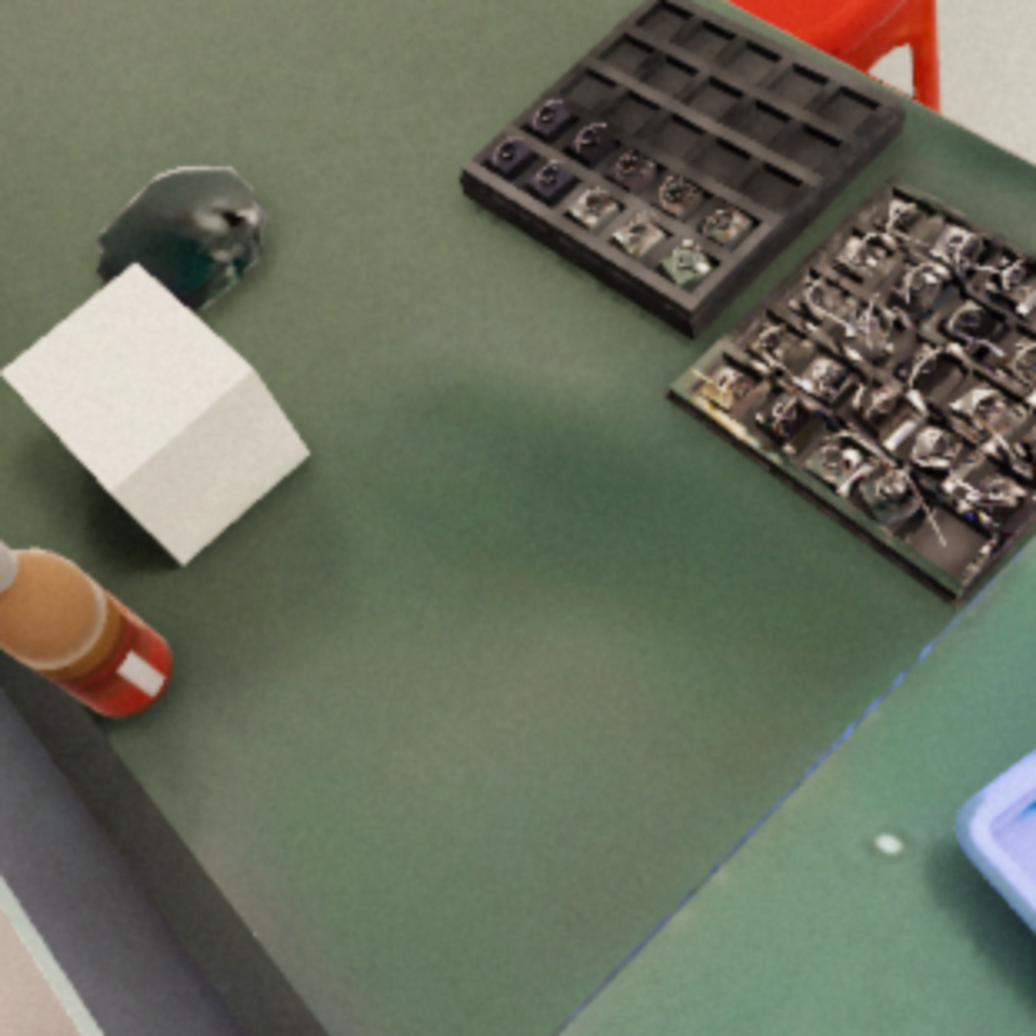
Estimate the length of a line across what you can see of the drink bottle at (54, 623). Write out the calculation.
Real span: about 6.4 cm
Endpoints: (27, 666), (86, 576)
Span in pixels = sqrt((86 - 27)^2 + (666 - 576)^2) = 108 px
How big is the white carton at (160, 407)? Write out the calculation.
Real span: about 18.2 cm
Endpoints: (74, 313), (250, 506)
Span in pixels = sqrt((250 - 74)^2 + (506 - 313)^2) = 261 px
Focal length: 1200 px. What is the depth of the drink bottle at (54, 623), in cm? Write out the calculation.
Distance from the camera = focal length * real span / span in pixels = 1200 * 6.4 / 108 = 71.1 cm
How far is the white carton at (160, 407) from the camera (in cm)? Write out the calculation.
Distance from the camera = focal length * real span / span in pixels = 1200 * 18.2 / 261 = 83.7 cm
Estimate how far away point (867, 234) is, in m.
0.865
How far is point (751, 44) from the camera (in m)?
0.950
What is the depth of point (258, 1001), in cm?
146.4
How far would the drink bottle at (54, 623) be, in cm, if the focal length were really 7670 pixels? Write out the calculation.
Distance from the camera = focal length * real span / span in pixels = 7670 * 6.4 / 108 = 454.5 cm
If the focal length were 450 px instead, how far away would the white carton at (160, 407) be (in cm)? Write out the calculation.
Distance from the camera = focal length * real span / span in pixels = 450 * 18.2 / 261 = 31.4 cm
